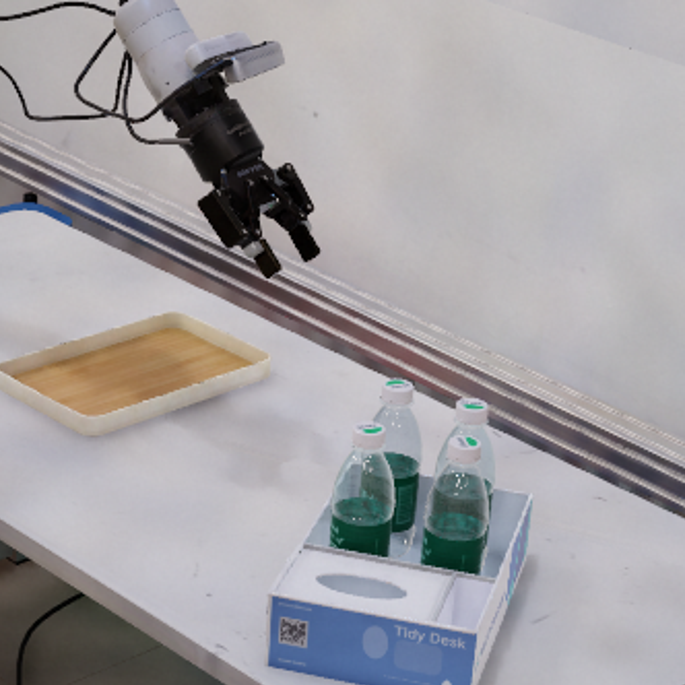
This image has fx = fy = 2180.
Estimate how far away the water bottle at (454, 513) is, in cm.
214.6
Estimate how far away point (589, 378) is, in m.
2.748
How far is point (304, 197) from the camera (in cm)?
231.0
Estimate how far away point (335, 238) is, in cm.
302.9
